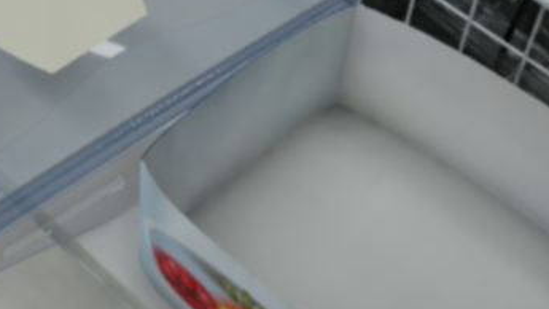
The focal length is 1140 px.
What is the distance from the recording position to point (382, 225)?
376 mm

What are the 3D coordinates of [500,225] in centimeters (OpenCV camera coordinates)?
(7.6, 2.4, 38.1)

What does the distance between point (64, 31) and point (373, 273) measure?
12.6 cm

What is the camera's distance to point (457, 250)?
372mm

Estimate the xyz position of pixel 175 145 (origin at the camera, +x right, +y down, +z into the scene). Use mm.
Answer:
(-29, -2, 338)

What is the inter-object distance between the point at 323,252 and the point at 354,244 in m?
0.011

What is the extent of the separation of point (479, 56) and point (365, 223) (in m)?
1.290

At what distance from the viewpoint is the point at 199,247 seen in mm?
310

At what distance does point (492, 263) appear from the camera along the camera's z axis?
37.0 cm

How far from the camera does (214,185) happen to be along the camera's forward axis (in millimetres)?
377

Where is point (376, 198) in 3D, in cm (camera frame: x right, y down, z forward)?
(3.4, 1.5, 38.3)

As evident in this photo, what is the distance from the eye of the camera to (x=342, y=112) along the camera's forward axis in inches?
16.08

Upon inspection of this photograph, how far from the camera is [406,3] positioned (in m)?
1.641

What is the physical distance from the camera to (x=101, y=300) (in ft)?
1.839

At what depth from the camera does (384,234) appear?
37.3 centimetres
